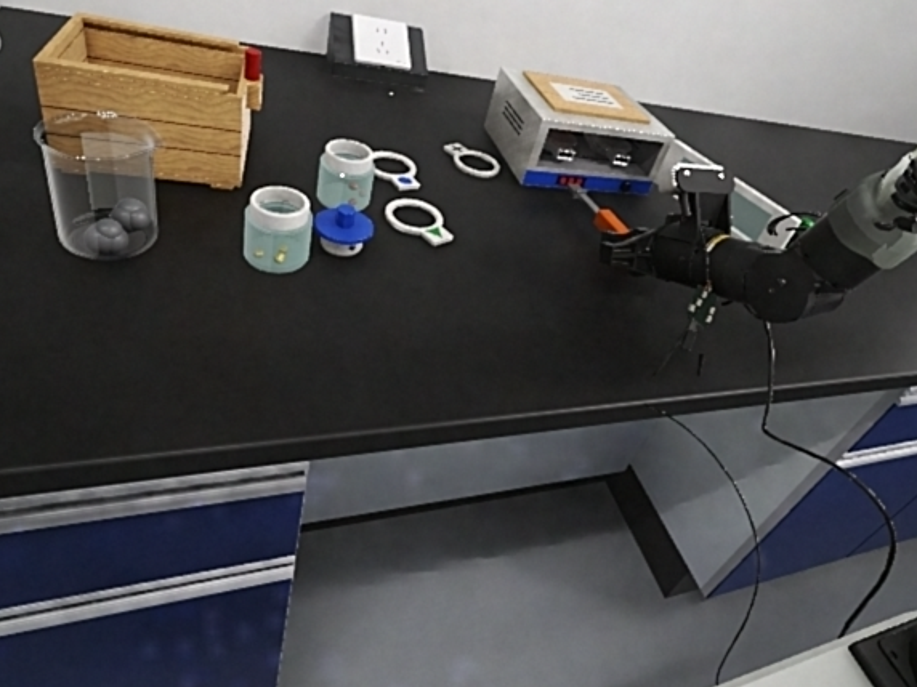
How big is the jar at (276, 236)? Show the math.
Physical size: about 7.4 cm
Endpoints: (274, 271), (281, 187)
Size in pixels = sqrt((281 - 274)^2 + (271 - 187)^2) = 84 px
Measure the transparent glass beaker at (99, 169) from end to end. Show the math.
Physical size: about 11.6 cm
Endpoints: (99, 110), (99, 259)
Size in pixels = 259 - 110 = 149 px
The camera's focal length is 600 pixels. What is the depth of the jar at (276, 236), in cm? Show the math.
Distance = focal length * physical size / size in pixels = 600 * 7.4 / 84 = 52.9 cm
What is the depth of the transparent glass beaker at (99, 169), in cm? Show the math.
Distance = focal length * physical size / size in pixels = 600 * 11.6 / 149 = 46.7 cm
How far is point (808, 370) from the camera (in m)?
0.628
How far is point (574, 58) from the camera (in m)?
1.115
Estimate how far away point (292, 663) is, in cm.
97.0
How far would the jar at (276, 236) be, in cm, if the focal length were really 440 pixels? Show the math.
Distance = focal length * physical size / size in pixels = 440 * 7.4 / 84 = 38.8 cm
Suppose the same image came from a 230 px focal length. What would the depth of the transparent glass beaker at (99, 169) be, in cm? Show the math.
Distance = focal length * physical size / size in pixels = 230 * 11.6 / 149 = 17.9 cm
